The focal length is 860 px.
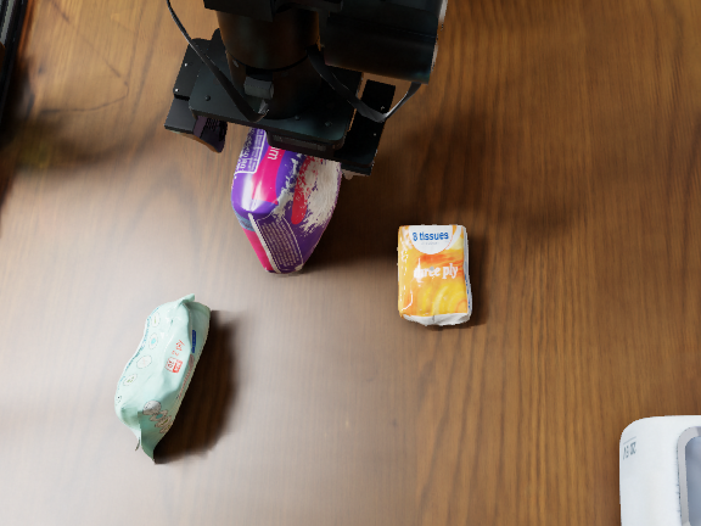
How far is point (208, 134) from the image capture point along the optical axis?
0.601 m

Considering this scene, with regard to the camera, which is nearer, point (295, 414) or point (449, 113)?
point (295, 414)

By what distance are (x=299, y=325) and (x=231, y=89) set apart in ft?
0.832

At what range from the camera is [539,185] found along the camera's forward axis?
70.4 cm

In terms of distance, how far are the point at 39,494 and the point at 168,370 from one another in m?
0.149

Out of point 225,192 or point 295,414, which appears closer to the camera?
point 295,414

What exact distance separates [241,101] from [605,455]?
0.358 m

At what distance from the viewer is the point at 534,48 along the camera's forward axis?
75.5cm

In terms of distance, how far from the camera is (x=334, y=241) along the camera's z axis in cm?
70.5

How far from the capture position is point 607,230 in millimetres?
682

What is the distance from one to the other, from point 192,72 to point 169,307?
17.4 cm

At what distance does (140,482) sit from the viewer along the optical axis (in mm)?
645

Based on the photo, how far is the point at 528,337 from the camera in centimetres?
65.5

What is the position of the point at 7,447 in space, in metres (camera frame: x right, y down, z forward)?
(-0.268, 0.144, 0.668)

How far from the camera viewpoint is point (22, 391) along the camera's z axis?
2.247 ft

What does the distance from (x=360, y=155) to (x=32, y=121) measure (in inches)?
15.25

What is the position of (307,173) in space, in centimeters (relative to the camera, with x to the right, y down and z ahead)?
(-3.1, -6.4, 61.3)

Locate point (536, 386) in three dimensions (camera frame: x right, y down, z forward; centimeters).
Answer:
(13.7, 9.1, 64.0)

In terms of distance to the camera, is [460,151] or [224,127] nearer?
[224,127]

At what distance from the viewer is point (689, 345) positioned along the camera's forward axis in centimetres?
64.0

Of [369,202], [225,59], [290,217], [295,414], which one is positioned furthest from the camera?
[369,202]

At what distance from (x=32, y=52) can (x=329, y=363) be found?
430 mm

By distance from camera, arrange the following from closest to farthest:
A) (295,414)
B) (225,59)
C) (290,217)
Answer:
1. (225,59)
2. (290,217)
3. (295,414)
